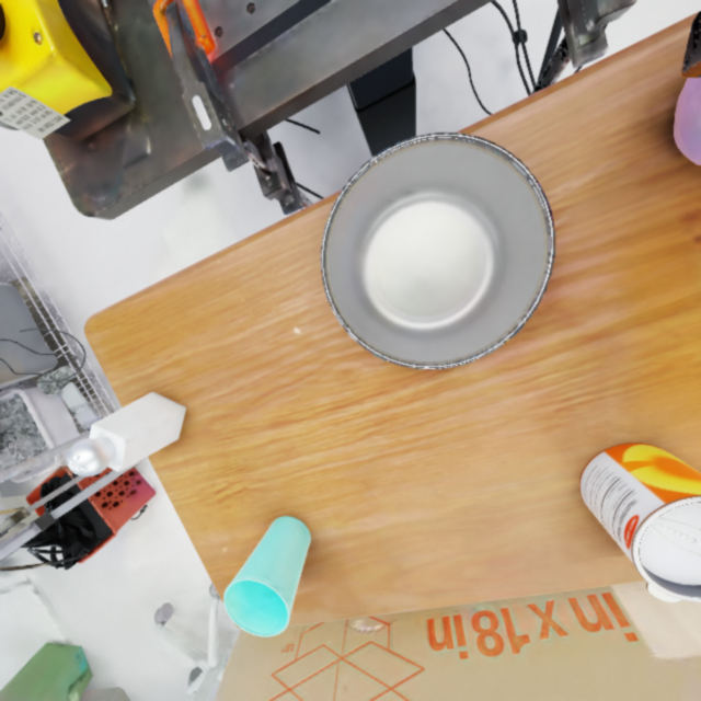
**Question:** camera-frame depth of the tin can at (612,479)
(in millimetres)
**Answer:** Roughly 193 millimeters.

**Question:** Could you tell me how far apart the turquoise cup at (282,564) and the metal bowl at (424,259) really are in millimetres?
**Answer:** Roughly 241 millimeters.

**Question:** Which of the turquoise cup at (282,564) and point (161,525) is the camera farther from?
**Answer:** Point (161,525).

